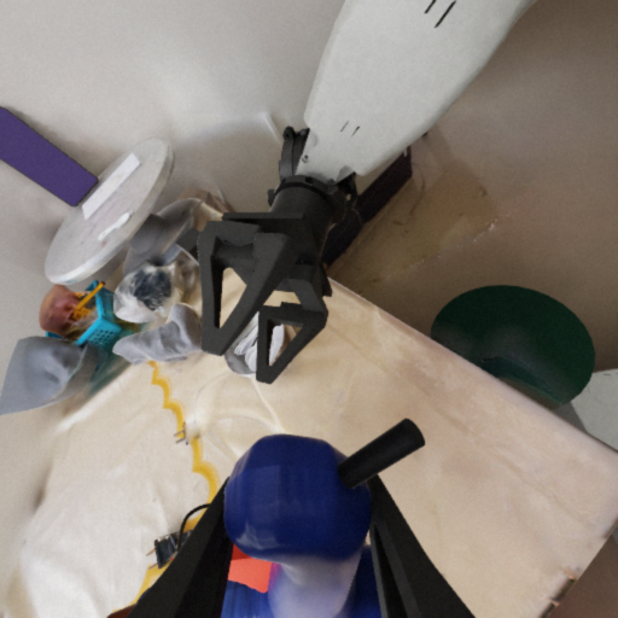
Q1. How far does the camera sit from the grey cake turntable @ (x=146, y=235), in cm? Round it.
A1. 56

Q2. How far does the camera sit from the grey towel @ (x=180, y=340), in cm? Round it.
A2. 42

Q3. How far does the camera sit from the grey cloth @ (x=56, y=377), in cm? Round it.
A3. 48

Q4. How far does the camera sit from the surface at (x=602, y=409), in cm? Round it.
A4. 58

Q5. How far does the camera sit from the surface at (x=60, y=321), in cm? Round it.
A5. 52

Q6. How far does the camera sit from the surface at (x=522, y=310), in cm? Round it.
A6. 61

